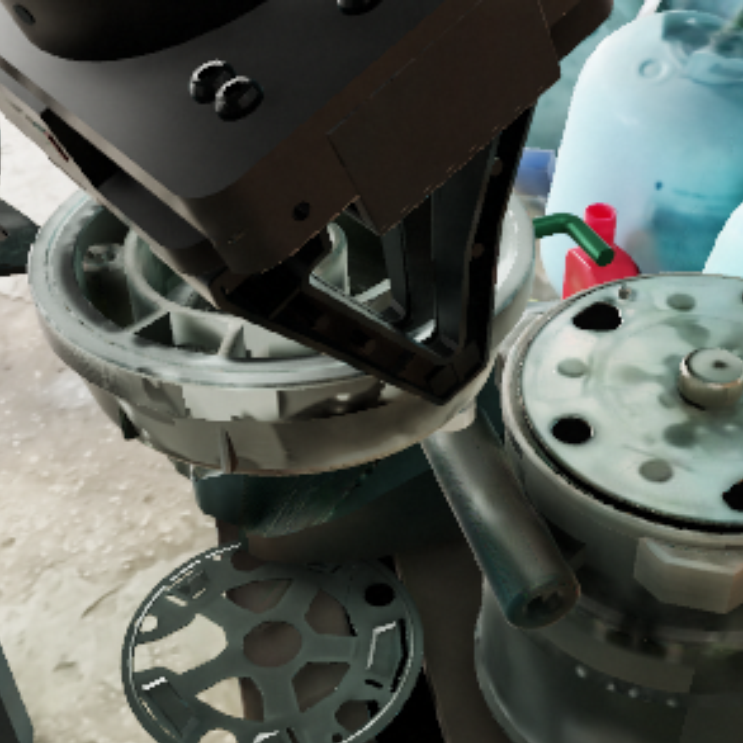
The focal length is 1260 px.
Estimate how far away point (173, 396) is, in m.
0.237
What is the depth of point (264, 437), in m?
0.244
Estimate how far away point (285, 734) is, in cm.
38.8
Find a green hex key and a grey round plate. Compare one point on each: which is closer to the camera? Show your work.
Green hex key: at (604, 257), depth ≈ 46.7 cm
Grey round plate: at (374, 650), depth ≈ 40.9 cm
Depths: 40.9 < 46.7
Closer to the camera: grey round plate
